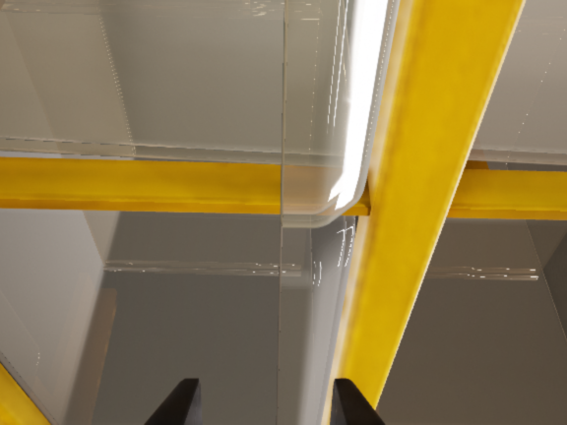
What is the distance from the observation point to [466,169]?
9.2 centimetres

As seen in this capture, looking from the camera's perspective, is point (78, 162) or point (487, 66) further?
point (78, 162)

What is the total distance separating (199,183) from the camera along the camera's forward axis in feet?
0.291

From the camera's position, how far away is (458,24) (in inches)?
2.39

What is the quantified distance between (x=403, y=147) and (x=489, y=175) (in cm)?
2.5

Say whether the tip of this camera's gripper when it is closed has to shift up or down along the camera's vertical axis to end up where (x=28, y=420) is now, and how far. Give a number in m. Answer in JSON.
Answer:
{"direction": "down", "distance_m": 0.022}

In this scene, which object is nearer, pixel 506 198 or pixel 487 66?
pixel 487 66

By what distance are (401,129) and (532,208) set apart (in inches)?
1.17

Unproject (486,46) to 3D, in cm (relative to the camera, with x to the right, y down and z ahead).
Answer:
(2.3, -1.9, 6.3)

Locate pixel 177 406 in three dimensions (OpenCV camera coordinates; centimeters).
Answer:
(-1.7, 3.0, 8.9)

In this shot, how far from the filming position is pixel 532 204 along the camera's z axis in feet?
0.286

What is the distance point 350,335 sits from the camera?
0.115 m

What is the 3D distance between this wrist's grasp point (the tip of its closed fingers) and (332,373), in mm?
40

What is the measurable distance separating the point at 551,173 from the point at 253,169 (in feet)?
0.163

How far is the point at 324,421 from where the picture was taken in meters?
0.163

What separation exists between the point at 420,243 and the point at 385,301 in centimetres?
1.8

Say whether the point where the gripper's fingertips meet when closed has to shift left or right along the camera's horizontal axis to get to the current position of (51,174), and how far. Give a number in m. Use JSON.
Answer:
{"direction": "left", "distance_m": 0.033}

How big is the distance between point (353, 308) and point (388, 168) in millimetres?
39

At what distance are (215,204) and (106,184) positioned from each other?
1.7cm

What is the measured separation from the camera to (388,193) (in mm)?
82

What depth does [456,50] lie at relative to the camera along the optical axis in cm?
6.3

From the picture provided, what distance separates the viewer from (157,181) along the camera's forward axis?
0.089 m

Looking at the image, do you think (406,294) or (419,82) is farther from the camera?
(406,294)

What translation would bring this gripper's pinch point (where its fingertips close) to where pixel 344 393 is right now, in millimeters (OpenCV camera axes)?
(13, -5, -11)

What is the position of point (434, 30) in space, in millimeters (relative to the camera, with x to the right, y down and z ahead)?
(17, -20, 61)
